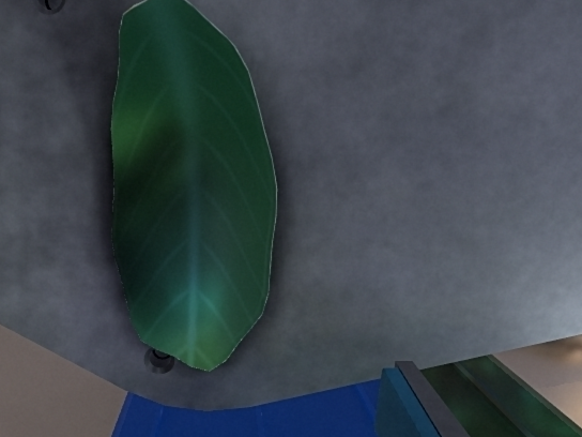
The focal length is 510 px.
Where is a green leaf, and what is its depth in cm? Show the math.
Position in the image: (170, 175)
Edges: (114, 180), (275, 180)
Apparent size = 275 - 114 = 161 px
Physical size ≈ 5.6 cm
Distance = focal length * physical size / apparent size = 510 * 5.6 / 161 = 17.7 cm
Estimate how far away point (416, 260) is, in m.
0.195
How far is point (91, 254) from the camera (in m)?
0.197
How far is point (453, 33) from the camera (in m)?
0.173
